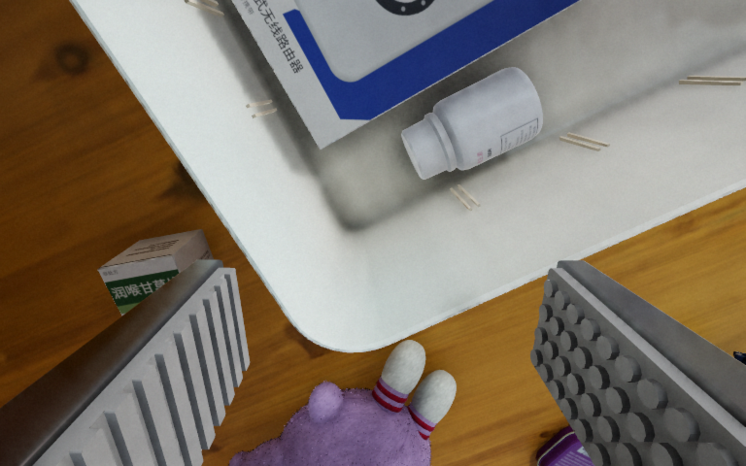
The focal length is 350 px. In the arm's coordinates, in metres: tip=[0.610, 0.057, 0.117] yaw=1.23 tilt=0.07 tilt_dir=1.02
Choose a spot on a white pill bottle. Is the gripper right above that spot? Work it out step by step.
White pill bottle: at (476, 125)
Going straight down, the gripper lands at: (364, 180)
Offset right in the picture ≈ 0.044 m
Offset up in the picture ≈ 0.028 m
Picture right, in the arm's axes = (cos(yaw), sin(yaw)) = (cos(1.23), sin(1.23)) = (0.334, 0.942)
Picture up, in the arm's axes = (-sin(yaw), cos(yaw)) = (-0.942, 0.334)
Move = offset right * picture right + offset up * picture up = 0.044 * (0.334, 0.942) + 0.028 * (-0.942, 0.334) = (-0.012, 0.051) m
Goal = tip + move = (0.610, 0.057) + (-0.012, 0.051) = (0.598, 0.108) m
Length of the move = sqrt((-0.012)^2 + 0.051^2) = 0.052 m
Lined up (within 0.02 m)? 0.052 >= 0.02, so no
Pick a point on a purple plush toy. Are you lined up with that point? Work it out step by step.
Purple plush toy: at (387, 433)
Going straight down, the gripper lands at: (364, 180)
Offset right in the picture ≈ 0.010 m
Offset up in the picture ≈ -0.135 m
Picture right, in the arm's axes = (cos(yaw), sin(yaw)) = (cos(1.23), sin(1.23)) = (0.334, 0.942)
Picture up, in the arm's axes = (-sin(yaw), cos(yaw)) = (-0.942, 0.334)
Move = offset right * picture right + offset up * picture up = 0.010 * (0.334, 0.942) + (-0.135) * (-0.942, 0.334) = (0.131, -0.036) m
Goal = tip + move = (0.610, 0.057) + (0.131, -0.036) = (0.741, 0.021) m
Length of the move = sqrt(0.131^2 + (-0.036)^2) = 0.136 m
Lined up (within 0.02 m)? 0.136 >= 0.02, so no
